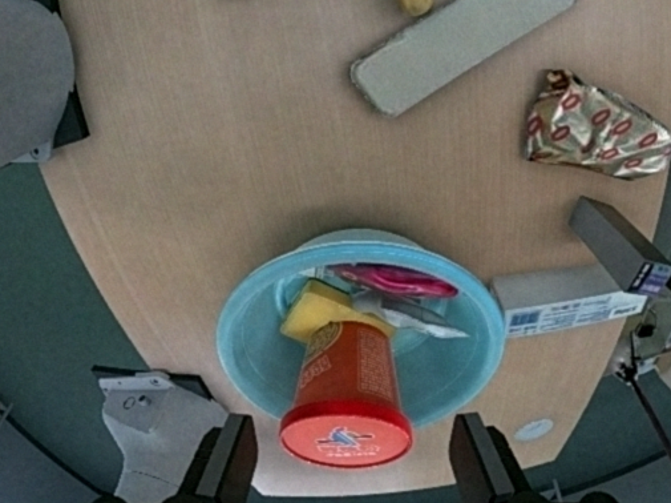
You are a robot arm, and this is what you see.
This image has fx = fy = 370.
<question>Which direction, left or right, aligns the end effector with the flat case at <397, 85>? Reply in plain English.</question>
<answer>Relative to the end effector, the flat case at <397, 85> falls on the right.</answer>
<question>Compared with the jaws, is the gold snack bag at <589, 135> on the left or the right? Reply in plain English.</question>
<answer>The side of the gripper that the gold snack bag at <589, 135> is on is the right.</answer>
<question>how much to nudge the hand left or right for the yellow sponge at <302, 313>
A rough figure will do. Reply in plain English.</question>
<answer>The lateral move that lines the hand up with the yellow sponge at <302, 313> is 0.05 m left.</answer>
